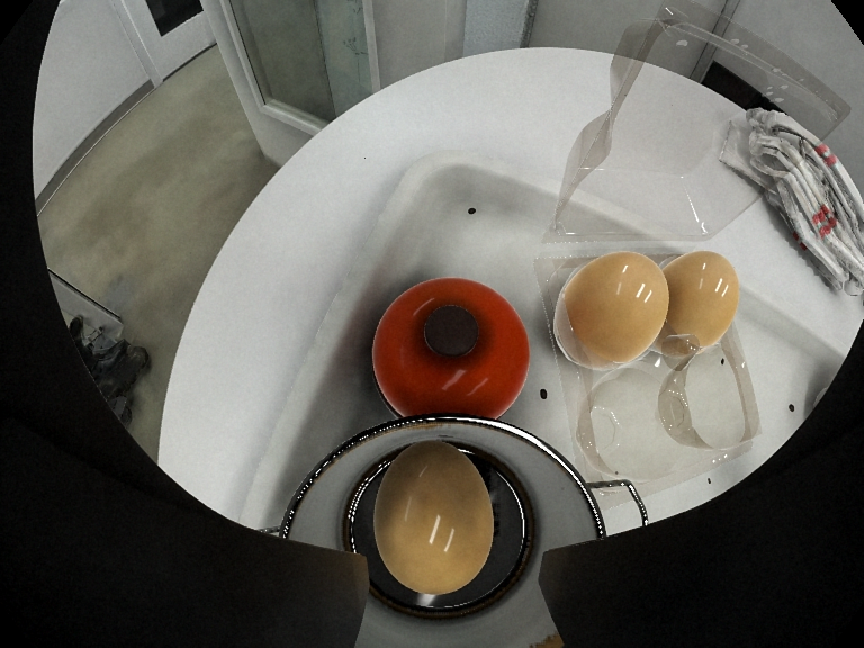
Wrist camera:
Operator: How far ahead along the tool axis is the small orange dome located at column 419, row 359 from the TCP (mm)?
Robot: ~54 mm.
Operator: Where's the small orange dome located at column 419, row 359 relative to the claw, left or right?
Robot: Left.
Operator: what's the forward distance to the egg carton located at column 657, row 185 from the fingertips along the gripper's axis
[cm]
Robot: ~6.8 cm.
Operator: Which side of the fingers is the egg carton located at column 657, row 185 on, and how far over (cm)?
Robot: 10.2 cm to the right.
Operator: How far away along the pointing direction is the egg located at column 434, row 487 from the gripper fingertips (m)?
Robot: ~0.030 m.
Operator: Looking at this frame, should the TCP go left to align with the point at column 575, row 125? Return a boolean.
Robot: False
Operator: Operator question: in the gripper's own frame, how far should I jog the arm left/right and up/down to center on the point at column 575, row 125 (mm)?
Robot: 114 mm to the right; 220 mm up.
